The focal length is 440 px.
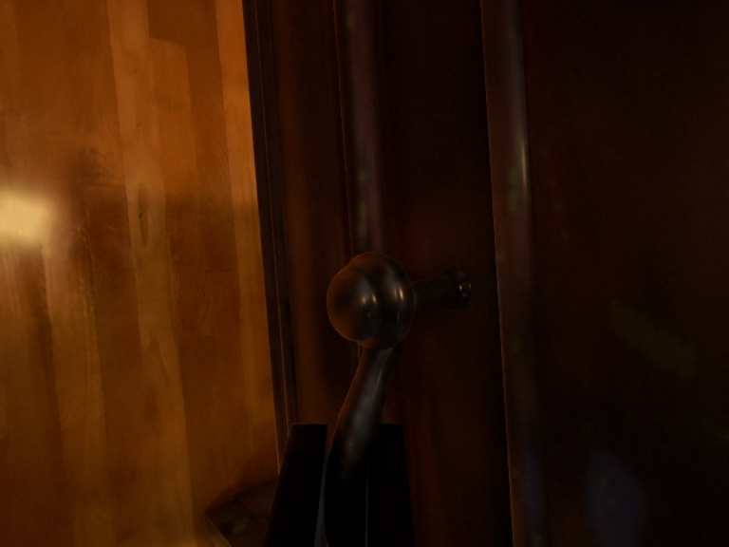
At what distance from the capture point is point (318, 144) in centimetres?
11.9

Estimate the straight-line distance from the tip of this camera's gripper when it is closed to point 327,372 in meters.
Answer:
0.036

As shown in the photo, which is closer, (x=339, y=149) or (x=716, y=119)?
(x=716, y=119)

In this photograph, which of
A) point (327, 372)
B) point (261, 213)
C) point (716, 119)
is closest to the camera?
point (716, 119)

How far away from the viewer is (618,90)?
0.200 ft

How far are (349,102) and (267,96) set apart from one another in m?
0.045

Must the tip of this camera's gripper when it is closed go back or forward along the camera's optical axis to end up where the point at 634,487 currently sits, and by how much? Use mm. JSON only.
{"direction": "back", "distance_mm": 27}

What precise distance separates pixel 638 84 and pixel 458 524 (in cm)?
9.7

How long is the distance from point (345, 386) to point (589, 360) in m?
0.067

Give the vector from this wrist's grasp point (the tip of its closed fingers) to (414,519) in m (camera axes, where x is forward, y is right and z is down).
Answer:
(0.025, 0.017, 0.026)

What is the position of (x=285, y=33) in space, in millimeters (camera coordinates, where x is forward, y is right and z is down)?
(129, -23, -71)

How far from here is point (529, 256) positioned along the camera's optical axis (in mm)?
74

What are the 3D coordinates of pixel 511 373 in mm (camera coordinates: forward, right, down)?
(77, 26, 18)

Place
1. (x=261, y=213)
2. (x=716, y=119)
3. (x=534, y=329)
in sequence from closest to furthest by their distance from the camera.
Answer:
(x=716, y=119), (x=534, y=329), (x=261, y=213)

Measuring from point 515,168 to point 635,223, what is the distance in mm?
21

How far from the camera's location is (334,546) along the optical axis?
7.7 centimetres

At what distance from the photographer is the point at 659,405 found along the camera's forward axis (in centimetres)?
6.0

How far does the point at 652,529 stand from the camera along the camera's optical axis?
0.203 ft

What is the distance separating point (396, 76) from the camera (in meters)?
0.109

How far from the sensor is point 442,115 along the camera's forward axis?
99mm

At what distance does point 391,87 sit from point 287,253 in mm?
59

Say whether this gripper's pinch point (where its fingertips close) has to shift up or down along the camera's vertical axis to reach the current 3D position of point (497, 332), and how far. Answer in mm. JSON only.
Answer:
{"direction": "up", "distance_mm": 26}

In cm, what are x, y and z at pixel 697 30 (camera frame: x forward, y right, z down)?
(5.4, 4.1, -3.0)

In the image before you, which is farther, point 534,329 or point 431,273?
point 431,273

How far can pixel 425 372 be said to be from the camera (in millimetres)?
109

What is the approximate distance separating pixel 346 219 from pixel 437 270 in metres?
0.027

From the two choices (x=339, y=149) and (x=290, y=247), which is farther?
(x=290, y=247)
